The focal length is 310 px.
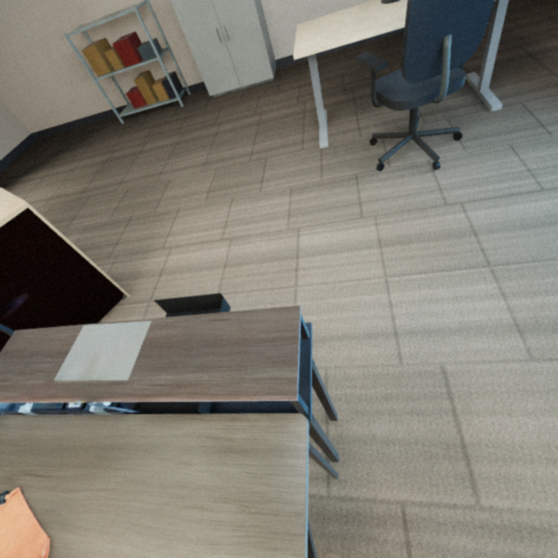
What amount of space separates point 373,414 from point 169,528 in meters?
0.936

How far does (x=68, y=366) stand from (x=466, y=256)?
1760mm

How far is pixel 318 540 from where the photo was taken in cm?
108.0

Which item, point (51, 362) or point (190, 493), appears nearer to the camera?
point (190, 493)

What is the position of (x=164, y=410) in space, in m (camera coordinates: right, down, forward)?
(-0.274, 0.313, 0.736)

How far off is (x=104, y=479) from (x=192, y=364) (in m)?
0.301

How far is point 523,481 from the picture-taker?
40.60 inches

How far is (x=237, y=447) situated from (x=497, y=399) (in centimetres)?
110.2

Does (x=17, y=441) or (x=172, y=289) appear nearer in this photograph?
(x=17, y=441)

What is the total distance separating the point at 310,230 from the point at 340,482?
141.3 cm

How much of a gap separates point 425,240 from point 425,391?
87.0 centimetres

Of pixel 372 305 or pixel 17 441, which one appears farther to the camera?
pixel 372 305

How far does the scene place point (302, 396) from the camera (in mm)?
672

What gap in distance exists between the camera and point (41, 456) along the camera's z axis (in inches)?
28.27

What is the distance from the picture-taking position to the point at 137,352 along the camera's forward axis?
709 millimetres

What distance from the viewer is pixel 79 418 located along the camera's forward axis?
2.474 ft

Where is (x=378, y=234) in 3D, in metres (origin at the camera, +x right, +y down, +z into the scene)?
(0.608, -0.268, 1.874)

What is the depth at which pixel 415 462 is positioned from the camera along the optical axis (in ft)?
3.744

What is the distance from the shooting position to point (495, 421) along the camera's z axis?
1152 mm

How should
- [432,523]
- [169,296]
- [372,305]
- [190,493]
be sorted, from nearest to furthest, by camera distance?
[190,493] < [432,523] < [372,305] < [169,296]

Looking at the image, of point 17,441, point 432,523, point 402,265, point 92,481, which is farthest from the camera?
point 402,265

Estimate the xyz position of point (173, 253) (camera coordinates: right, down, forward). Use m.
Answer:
(-0.795, -0.193, 2.311)

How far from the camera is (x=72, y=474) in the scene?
2.200 ft
